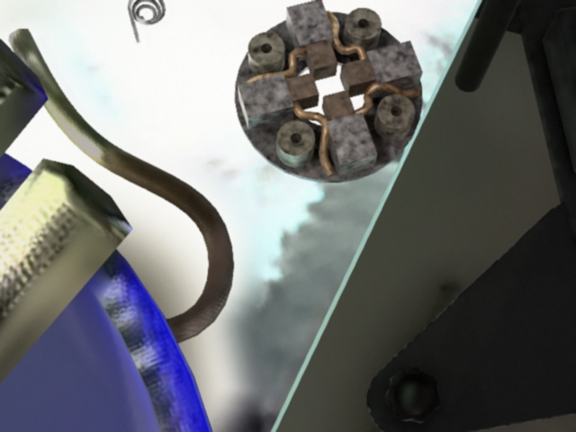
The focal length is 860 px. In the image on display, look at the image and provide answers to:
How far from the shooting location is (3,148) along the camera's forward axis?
0.17 meters

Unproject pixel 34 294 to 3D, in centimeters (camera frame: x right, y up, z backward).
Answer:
(-4.6, -1.4, -15.6)

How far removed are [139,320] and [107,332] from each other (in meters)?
0.02

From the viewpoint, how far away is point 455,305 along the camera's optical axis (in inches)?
43.43

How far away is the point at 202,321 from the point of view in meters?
0.25

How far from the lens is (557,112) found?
1.19 m

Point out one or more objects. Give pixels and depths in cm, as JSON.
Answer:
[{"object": "small metal spring", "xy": [136, 13], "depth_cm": 29.1}, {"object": "round grey-brown plate", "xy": [301, 44], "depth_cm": 27.8}, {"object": "dark brown hook", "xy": [213, 223], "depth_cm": 26.0}]

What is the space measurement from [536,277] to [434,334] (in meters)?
0.16

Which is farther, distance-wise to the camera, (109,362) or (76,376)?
(76,376)

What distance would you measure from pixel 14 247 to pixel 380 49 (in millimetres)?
158

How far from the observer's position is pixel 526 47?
1.23m

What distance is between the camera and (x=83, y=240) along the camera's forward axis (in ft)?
0.50

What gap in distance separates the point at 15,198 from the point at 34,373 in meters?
0.11

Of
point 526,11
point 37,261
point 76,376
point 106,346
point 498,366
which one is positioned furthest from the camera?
point 526,11

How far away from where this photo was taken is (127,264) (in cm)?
17.7

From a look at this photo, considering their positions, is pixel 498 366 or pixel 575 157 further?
pixel 575 157

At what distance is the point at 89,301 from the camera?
0.600 feet

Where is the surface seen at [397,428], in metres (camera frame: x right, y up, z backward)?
(0.134, -0.260, -1.052)
